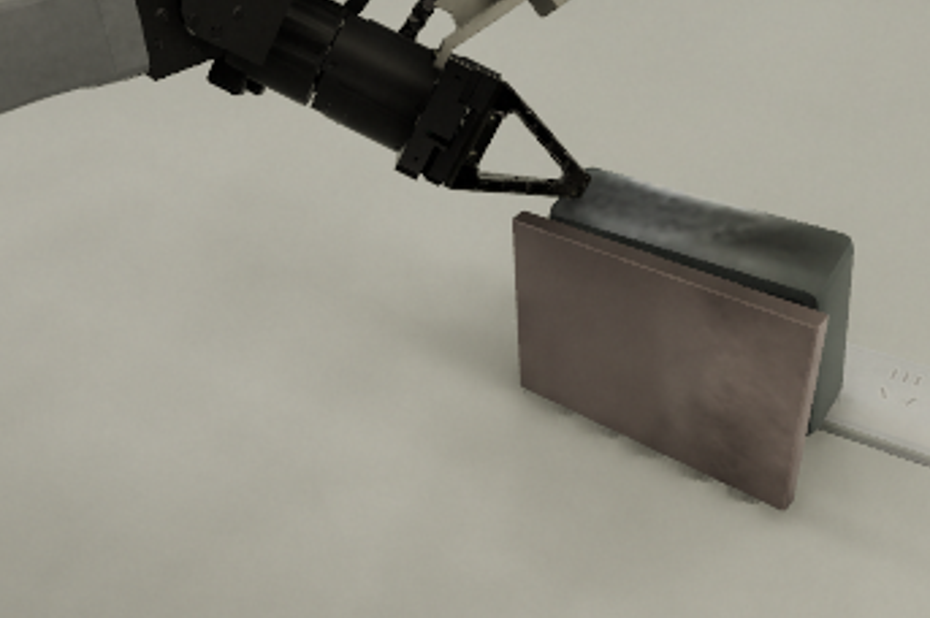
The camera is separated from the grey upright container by 0.493 m.
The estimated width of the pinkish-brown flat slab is 0.175 m.
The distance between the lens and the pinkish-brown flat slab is 0.505 m.
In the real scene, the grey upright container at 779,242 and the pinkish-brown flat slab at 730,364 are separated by 0.066 m, point to point.
